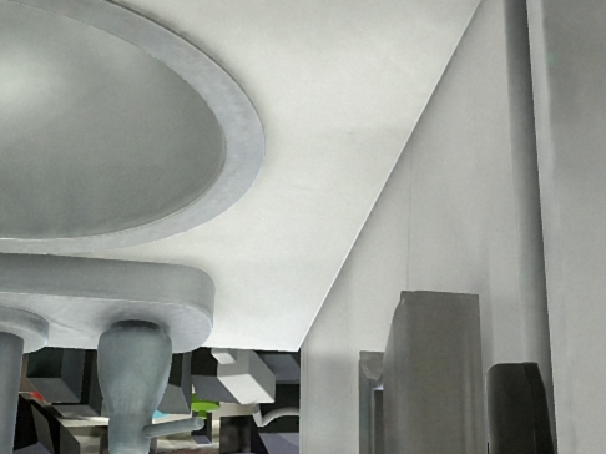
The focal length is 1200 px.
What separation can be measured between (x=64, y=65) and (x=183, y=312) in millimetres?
97

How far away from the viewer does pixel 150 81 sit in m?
0.396

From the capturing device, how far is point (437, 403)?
25.6 cm

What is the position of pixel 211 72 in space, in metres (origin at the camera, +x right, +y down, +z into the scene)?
(-0.023, -0.039, 0.310)

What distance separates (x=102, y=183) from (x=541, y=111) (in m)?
0.199

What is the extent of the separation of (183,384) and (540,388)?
1.144 m

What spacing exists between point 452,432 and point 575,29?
0.295ft

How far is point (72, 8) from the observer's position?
286 mm

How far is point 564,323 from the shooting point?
0.227 meters

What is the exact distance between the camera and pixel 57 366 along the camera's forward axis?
1.002m

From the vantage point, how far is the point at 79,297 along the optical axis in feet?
1.396

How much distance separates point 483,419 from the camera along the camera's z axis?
25.6 centimetres

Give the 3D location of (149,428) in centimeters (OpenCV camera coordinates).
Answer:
(-5.5, 7.2, 43.0)

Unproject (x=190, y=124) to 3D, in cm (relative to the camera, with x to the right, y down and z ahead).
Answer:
(-3.6, -3.3, 38.5)

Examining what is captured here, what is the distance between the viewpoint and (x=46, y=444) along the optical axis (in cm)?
145.8

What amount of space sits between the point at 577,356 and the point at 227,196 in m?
0.173

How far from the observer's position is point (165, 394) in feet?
4.182
